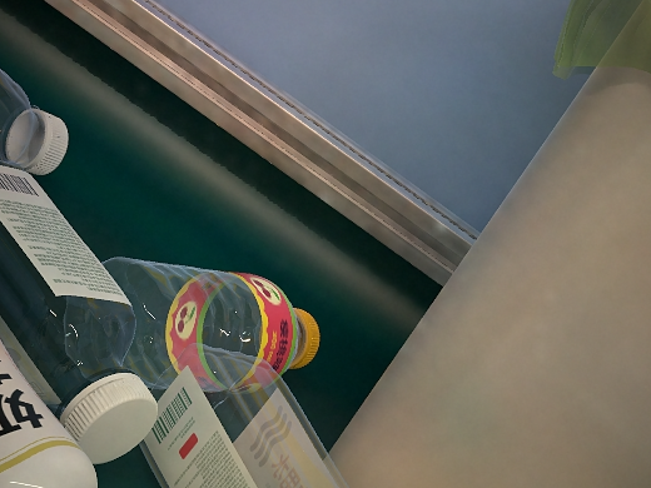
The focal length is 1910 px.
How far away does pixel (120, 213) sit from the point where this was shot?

Approximately 101.8 centimeters.

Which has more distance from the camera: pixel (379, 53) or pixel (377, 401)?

Pixel (379, 53), by depth.

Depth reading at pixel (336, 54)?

Around 107.7 centimeters.

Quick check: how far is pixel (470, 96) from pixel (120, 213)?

About 21.1 centimeters apart.

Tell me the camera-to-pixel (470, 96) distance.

It's about 107.9 centimeters away.

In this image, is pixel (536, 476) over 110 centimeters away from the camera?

No.

